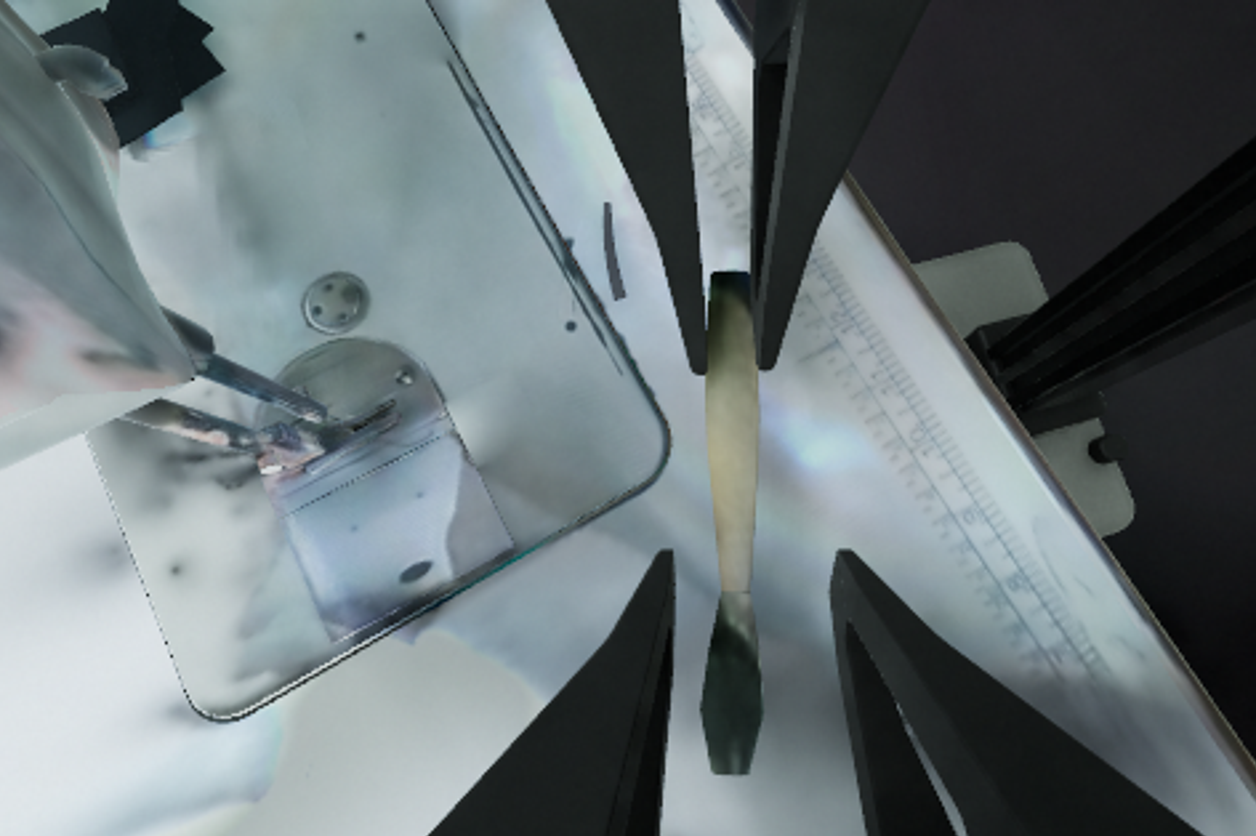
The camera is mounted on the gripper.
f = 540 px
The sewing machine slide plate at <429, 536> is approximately 1.8 inches in width.
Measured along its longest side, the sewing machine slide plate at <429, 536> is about 2.5 inches.
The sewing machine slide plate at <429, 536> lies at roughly 7.0 inches from the camera.
